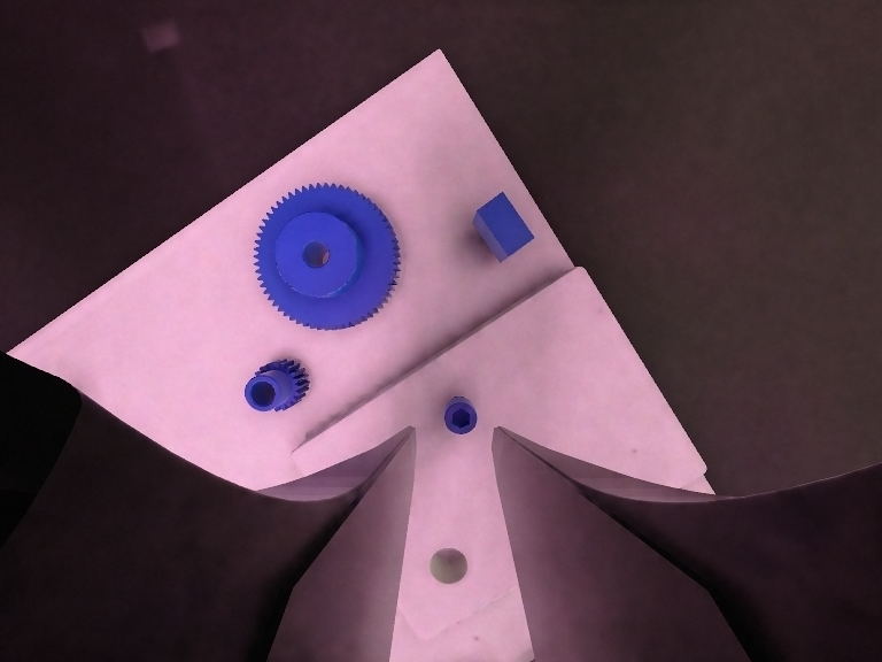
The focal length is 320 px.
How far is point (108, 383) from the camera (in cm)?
15.1
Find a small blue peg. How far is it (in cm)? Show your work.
Location: (464, 412)
Edge pixels: (461, 396), (461, 434)
Size in the image = 434 - 396 = 38 px
Physical size ≈ 1.4 cm
Depth = focal length × physical size / size in the image = 320 × 1.4 / 38 = 11.8 cm
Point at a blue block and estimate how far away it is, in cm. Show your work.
Location: (510, 228)
Edge pixels: (485, 204), (517, 250)
Size in the image = √((517 - 485)² + (250 - 204)²) = 56 px
Physical size ≈ 2.1 cm
Depth = focal length × physical size / size in the image = 320 × 2.1 / 56 = 12.0 cm
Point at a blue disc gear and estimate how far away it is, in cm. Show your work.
Location: (364, 286)
Edge pixels: (303, 186), (350, 327)
Size in the image = √((350 - 303)² + (327 - 186)²) = 149 px
Physical size ≈ 6.2 cm
Depth = focal length × physical size / size in the image = 320 × 6.2 / 149 = 13.3 cm
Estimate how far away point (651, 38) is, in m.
0.145
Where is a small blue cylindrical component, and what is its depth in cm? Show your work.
Location: (283, 393)
Edge pixels: (266, 365), (287, 409)
Size in the image = √((287 - 266)² + (409 - 365)²) = 49 px
Physical size ≈ 2.2 cm
Depth = focal length × physical size / size in the image = 320 × 2.2 / 49 = 14.4 cm
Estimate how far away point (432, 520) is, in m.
0.141
